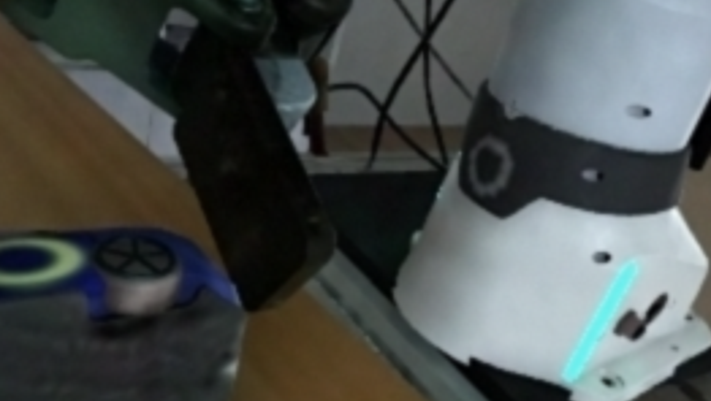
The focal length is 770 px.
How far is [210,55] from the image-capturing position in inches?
4.99

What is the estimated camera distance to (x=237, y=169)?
0.121 m

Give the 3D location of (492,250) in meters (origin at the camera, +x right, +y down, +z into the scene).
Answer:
(0.074, 0.028, 0.432)

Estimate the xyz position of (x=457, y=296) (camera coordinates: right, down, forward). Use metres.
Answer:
(0.058, 0.056, 0.446)

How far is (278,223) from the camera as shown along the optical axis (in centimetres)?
11.4

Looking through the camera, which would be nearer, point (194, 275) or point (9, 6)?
point (194, 275)

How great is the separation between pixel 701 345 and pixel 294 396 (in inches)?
18.20

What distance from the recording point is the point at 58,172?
17.2 cm

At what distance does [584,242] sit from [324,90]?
0.312m

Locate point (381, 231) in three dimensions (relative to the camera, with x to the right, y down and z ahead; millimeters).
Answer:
(18, 23, 559)

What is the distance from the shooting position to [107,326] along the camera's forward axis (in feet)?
0.275

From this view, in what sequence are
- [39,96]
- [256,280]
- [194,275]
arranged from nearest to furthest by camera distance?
[194,275]
[256,280]
[39,96]

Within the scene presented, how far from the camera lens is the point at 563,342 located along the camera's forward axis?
431 mm

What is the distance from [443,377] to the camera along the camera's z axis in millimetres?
438

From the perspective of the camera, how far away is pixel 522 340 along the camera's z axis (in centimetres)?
43.4

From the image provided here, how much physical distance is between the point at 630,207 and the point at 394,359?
0.169 metres

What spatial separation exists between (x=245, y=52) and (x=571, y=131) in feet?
0.991

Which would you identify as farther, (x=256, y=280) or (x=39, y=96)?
(x=39, y=96)

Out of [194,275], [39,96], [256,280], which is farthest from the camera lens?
[39,96]

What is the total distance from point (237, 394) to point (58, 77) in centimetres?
14.3

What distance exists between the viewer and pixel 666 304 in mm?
491

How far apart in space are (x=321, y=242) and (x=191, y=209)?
6.8cm
